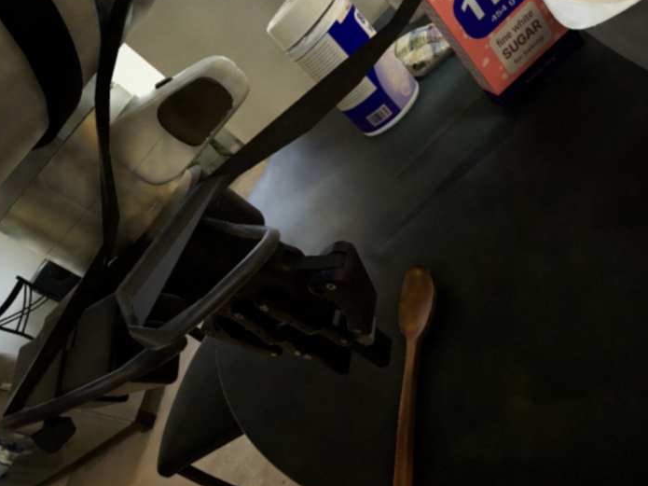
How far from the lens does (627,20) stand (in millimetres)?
225

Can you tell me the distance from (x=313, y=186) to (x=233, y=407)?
0.361m

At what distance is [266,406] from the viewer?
48.9 centimetres

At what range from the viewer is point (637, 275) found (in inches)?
11.18

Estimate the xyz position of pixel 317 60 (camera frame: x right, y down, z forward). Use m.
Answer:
(-0.008, -0.240, 0.598)

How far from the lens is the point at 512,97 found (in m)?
0.469

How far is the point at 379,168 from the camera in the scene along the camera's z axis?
2.014 ft

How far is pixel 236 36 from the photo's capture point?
3.699 feet

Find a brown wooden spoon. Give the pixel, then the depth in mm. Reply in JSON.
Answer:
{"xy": [423, 289], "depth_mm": 408}

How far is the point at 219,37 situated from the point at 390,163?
751 mm

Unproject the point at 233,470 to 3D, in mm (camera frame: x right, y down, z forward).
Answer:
(-339, 855, 1727)

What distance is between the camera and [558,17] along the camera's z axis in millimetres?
225

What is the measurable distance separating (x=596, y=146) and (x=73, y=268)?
0.382 m

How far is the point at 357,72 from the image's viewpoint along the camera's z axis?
0.476 feet

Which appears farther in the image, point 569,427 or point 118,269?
point 569,427

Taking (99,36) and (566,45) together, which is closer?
(99,36)

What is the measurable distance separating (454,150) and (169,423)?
1101 mm

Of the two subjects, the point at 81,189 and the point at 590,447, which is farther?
the point at 590,447
